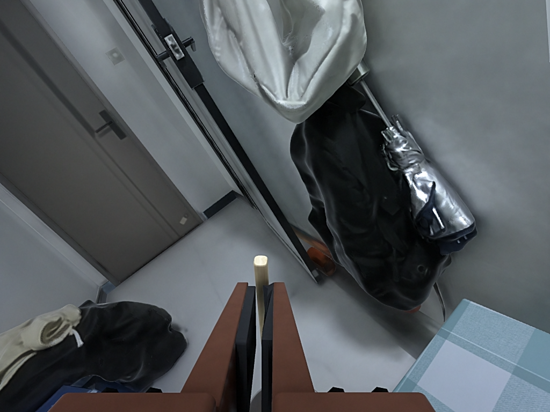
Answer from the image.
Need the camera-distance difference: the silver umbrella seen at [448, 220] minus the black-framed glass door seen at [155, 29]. About -32.2 cm
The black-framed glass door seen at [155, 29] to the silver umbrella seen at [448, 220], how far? About 84.9 cm
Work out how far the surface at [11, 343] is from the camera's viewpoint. About 105.2 cm
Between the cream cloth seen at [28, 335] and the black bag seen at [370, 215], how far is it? About 127.4 cm
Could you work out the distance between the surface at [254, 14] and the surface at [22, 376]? About 129.0 cm
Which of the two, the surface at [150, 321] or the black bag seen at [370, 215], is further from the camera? The surface at [150, 321]
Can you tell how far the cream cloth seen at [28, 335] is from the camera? About 103.0 cm
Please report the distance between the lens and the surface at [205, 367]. About 6.4 cm
